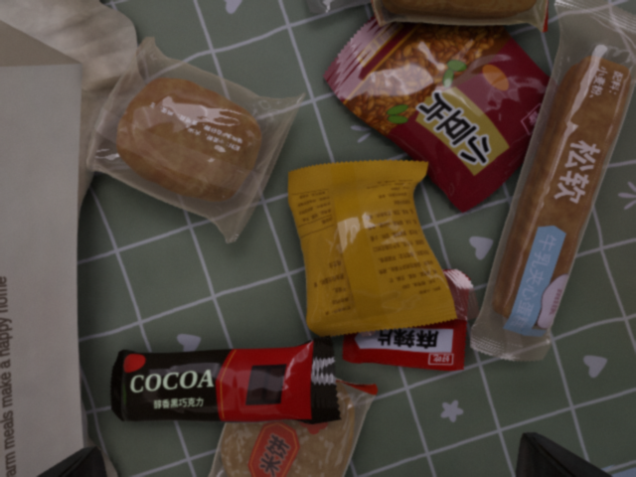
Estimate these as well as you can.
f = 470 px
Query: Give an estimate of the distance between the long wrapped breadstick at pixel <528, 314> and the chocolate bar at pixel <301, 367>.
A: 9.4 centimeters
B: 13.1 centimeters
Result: B: 13.1 centimeters
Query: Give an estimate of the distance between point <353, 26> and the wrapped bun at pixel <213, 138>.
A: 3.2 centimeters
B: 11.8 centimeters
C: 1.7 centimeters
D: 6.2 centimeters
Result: B: 11.8 centimeters
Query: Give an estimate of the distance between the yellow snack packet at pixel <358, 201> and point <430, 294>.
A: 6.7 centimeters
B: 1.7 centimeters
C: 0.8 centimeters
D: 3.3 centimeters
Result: A: 6.7 centimeters
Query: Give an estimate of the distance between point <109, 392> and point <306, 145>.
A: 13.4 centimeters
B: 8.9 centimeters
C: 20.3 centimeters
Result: C: 20.3 centimeters
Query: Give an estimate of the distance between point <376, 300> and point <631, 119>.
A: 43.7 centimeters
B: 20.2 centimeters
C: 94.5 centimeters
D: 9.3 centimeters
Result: B: 20.2 centimeters
